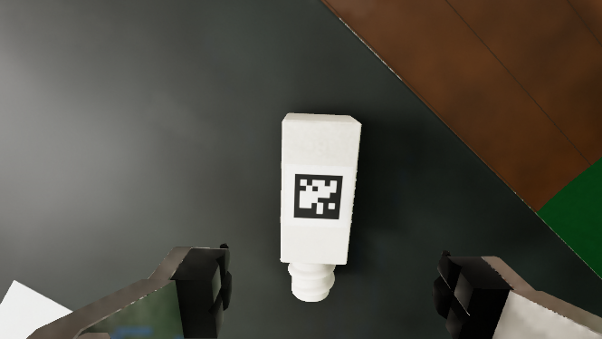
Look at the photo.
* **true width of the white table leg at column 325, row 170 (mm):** 30
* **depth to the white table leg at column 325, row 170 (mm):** 120
